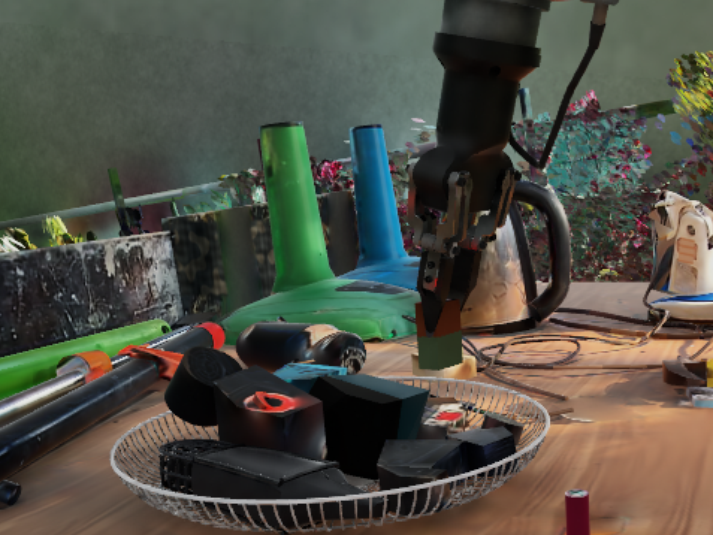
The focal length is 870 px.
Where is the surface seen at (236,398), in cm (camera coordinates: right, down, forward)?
(-9.7, 10.7, 71.2)

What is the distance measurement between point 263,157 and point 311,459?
0.922 metres

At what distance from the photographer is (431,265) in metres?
0.583

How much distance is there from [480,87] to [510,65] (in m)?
0.023

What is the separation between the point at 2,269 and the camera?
1198 mm

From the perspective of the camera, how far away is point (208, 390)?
2.402 feet

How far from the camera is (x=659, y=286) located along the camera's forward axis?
130.8 centimetres

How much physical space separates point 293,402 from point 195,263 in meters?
0.939

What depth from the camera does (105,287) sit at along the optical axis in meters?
1.366

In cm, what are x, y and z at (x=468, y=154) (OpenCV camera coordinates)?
(7.2, -7.1, 55.9)

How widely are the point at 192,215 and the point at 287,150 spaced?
234 mm

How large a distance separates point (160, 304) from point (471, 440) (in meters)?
0.895

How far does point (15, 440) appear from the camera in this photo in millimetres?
785

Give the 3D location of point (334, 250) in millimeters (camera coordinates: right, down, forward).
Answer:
(-49, -37, 2019)

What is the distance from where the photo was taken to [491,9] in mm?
532

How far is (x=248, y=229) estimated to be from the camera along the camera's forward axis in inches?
68.32

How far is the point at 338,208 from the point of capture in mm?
2031

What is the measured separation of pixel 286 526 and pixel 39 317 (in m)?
0.775
